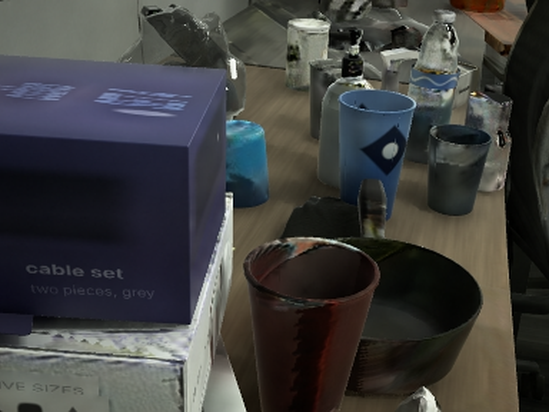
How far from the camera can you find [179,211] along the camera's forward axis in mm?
432

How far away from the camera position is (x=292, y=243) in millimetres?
592

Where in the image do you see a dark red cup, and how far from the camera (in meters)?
(305, 338), 0.531 meters

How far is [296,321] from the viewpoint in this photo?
525 mm

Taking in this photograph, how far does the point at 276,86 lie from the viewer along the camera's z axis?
1.421 meters

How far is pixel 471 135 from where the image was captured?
0.975 m

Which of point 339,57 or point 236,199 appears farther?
point 339,57

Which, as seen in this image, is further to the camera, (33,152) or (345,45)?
(345,45)

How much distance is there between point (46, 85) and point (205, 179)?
0.113 metres

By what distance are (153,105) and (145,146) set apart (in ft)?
0.207

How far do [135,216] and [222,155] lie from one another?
134 millimetres

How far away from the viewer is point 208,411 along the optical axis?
0.506 m

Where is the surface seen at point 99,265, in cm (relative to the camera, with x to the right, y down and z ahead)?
(-9.4, 3.2, 44.9)

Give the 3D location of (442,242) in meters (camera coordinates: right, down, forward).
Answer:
(0.184, 0.040, 0.897)

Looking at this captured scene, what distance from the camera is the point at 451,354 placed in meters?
0.638

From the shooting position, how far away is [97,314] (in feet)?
1.514

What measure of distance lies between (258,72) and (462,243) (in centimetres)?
70.8

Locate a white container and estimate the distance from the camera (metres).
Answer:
[310, 46], 1.365 metres

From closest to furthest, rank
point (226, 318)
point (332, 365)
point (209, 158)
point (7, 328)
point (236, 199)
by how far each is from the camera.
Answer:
1. point (7, 328)
2. point (209, 158)
3. point (332, 365)
4. point (226, 318)
5. point (236, 199)

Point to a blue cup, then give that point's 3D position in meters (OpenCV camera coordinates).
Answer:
(371, 126), at (0.102, -0.084, 0.869)
